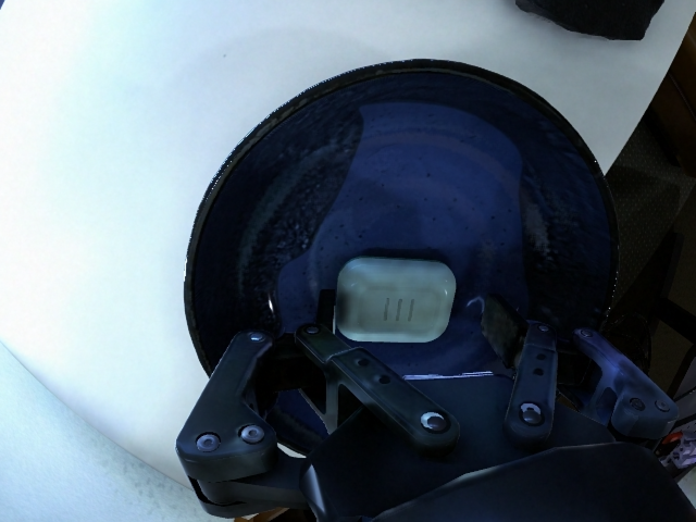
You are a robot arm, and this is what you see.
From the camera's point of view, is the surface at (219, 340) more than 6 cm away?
Yes.
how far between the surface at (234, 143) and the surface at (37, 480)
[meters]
About 0.311 m.
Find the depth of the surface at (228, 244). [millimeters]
About 140 mm.
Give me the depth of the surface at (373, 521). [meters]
About 0.041 m.
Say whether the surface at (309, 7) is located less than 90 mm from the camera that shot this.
No.
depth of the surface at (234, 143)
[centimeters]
About 16.7 cm.
